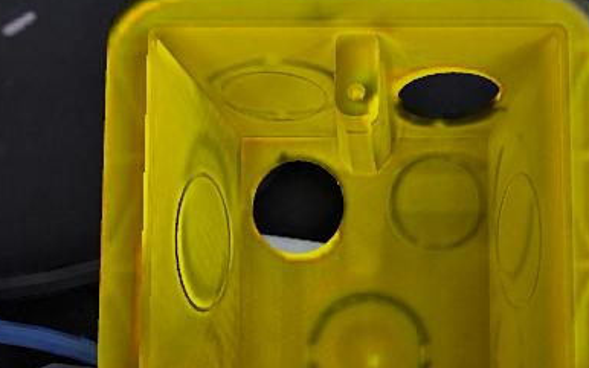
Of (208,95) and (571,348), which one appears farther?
(208,95)

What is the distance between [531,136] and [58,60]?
103 millimetres

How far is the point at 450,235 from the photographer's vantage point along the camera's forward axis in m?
0.162

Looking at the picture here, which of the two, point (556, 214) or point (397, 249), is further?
point (397, 249)

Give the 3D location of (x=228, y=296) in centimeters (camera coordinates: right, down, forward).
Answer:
(-1.2, 2.2, 15.9)

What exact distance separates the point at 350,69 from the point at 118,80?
35 mm

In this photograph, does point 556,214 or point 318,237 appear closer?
point 556,214

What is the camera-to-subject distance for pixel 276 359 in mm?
162

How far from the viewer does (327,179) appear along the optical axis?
0.175 metres

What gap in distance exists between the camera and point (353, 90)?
131mm

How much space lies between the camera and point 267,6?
0.421ft

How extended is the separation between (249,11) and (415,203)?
0.182 feet

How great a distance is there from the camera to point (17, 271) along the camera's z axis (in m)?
0.182

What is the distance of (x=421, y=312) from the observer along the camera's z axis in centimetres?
16.0

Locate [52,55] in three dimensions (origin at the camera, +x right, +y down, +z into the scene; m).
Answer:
(-0.051, -0.027, 0.184)

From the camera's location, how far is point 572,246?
0.387 feet

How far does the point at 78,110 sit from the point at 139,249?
6.6cm

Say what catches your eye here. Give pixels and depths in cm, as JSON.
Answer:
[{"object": "empty yellow wall box", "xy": [423, 359], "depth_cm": 15.9}]
